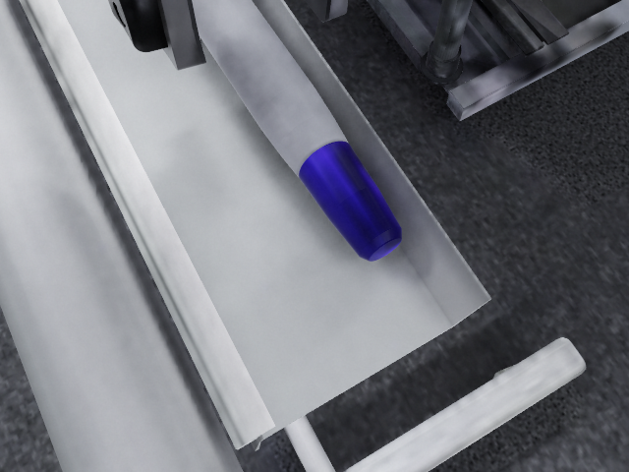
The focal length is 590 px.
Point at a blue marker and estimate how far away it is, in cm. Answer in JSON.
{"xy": [284, 94], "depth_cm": 14.8}
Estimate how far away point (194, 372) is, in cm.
16.1
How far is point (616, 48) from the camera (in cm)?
110.6
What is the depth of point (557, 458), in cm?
85.5
